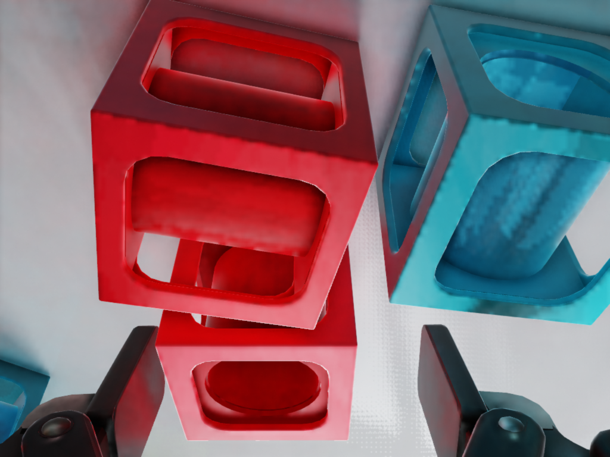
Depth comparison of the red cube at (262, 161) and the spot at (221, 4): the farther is the spot at (221, 4).
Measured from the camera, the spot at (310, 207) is 4 inches away.
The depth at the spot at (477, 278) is 4 inches.
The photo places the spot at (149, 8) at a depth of 4 inches.
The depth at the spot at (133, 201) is 4 inches.
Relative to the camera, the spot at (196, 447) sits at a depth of 10 inches.
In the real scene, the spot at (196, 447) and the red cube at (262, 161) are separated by 8 inches, point to point.
